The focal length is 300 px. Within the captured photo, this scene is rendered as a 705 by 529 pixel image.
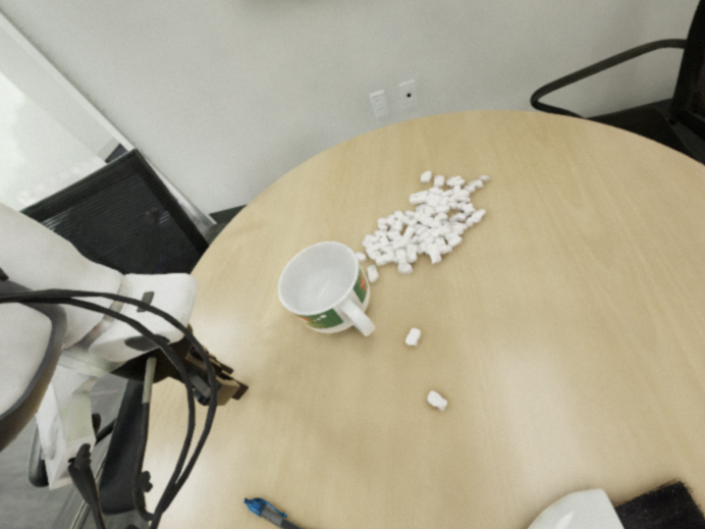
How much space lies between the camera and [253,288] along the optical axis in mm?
575

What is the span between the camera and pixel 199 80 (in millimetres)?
1378

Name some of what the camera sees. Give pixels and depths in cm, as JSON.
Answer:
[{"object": "white mug", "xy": [325, 285], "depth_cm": 50.3}, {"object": "blue pen", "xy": [279, 521], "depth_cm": 33.5}]

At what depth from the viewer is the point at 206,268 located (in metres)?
0.66

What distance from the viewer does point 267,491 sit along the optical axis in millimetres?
366

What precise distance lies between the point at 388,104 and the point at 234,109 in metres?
0.74

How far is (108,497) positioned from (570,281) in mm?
1019

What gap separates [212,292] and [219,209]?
1.60 m

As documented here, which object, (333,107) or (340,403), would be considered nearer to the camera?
(340,403)

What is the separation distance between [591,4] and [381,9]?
0.77 metres

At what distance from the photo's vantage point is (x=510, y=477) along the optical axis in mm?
299

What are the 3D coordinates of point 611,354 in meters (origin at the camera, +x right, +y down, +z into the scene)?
(0.284, 0.098, 0.328)

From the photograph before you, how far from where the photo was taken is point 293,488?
1.175 feet

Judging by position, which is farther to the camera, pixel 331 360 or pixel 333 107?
pixel 333 107

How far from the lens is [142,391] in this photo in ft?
2.83

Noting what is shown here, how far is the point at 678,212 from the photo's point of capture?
39.2cm

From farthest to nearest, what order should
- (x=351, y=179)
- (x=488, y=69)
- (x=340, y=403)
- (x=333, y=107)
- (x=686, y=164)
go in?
(x=333, y=107) → (x=488, y=69) → (x=351, y=179) → (x=686, y=164) → (x=340, y=403)

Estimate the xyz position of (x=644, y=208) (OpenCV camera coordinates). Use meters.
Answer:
(0.405, -0.078, 0.410)
